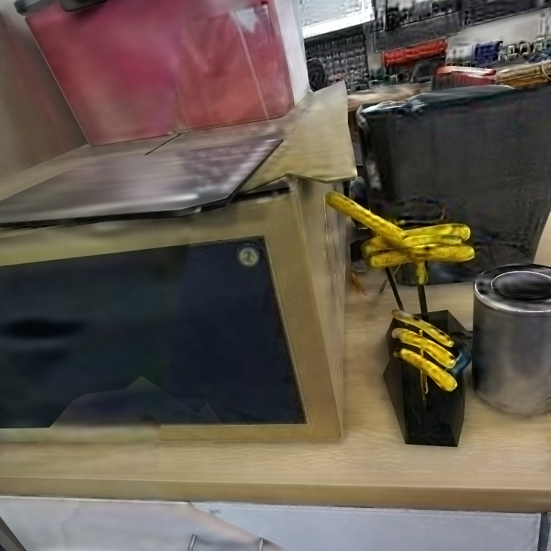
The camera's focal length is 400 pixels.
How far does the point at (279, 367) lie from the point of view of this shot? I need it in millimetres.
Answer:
452 mm.
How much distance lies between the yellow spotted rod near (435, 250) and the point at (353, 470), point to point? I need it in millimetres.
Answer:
275 mm.
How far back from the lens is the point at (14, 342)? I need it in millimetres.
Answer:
506 mm.
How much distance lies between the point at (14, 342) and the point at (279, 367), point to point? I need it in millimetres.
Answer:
335 mm.
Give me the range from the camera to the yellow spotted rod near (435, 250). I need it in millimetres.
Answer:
486 mm.
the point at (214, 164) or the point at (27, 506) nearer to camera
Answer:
The point at (214, 164).
